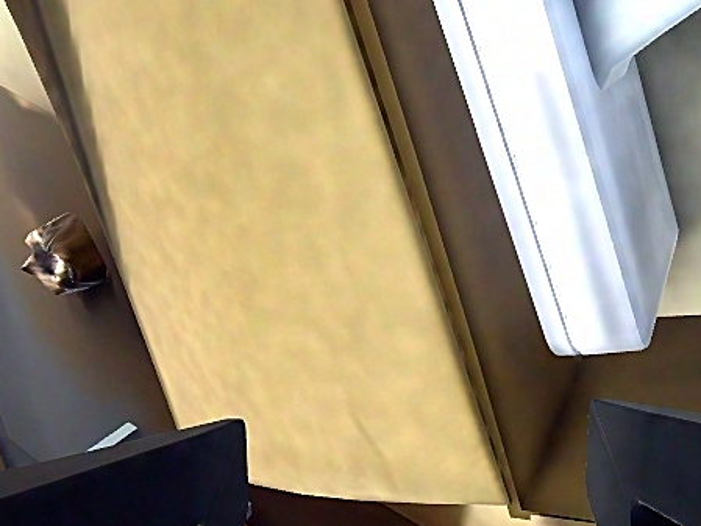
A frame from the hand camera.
Measured from the camera, the spot at pixel (x=78, y=517) is four centimetres away.
The camera is separated from the spot at pixel (x=512, y=197) by fourteen centimetres.
Of the spot at pixel (x=525, y=253) and the spot at pixel (x=113, y=267), the one with the larger depth is the spot at pixel (x=113, y=267).
Relative to the camera, the spot at pixel (x=514, y=467) sits at a depth of nineteen centimetres.
The camera sees the spot at pixel (x=361, y=312) at a depth of twenty centimetres.
The photo places the spot at pixel (x=259, y=476) at a depth of twenty-seven centimetres.
